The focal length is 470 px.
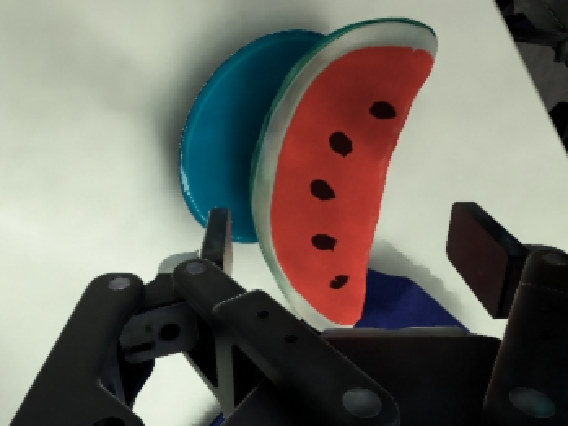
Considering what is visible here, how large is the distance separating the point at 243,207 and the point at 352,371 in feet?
0.477

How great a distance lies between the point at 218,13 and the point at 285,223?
0.086m

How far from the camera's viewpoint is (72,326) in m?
0.096

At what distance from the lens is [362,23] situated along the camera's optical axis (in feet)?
0.518

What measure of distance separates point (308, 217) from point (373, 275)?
0.361ft

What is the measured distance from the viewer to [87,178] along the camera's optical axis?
18.0cm

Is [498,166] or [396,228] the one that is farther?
[498,166]

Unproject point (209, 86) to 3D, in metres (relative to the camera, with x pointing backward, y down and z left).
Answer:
(-0.174, -0.047, 0.028)

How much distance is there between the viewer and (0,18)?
142mm

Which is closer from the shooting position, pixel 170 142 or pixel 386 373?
pixel 386 373

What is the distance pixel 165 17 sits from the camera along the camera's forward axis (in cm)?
17.0

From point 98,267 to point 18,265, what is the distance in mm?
32

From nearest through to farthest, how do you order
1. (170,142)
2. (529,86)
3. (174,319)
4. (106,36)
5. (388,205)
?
1. (174,319)
2. (106,36)
3. (170,142)
4. (388,205)
5. (529,86)

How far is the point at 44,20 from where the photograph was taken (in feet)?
0.490

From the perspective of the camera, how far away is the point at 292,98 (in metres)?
0.165

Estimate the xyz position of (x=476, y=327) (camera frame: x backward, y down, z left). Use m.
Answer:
(-0.412, 0.096, -0.159)

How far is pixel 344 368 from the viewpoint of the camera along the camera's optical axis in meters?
0.081
